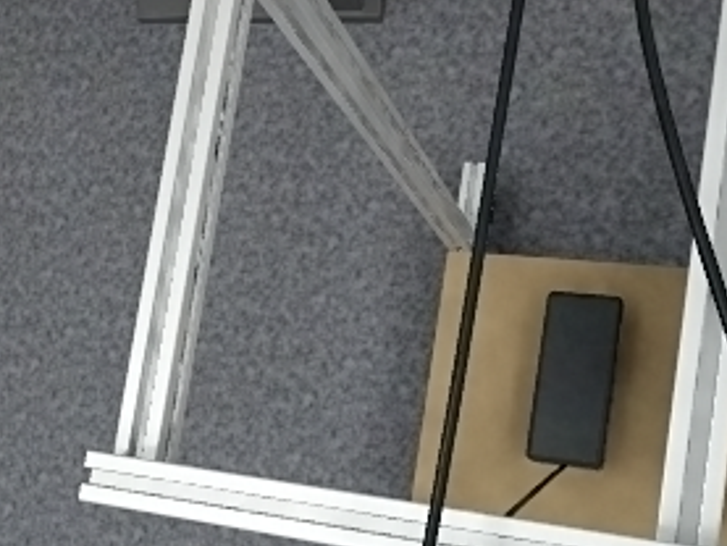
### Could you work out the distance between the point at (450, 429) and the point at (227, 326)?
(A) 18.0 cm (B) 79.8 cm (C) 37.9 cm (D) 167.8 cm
B

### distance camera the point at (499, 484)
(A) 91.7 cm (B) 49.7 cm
A

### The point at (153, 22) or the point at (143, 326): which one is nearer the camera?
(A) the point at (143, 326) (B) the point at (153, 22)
A

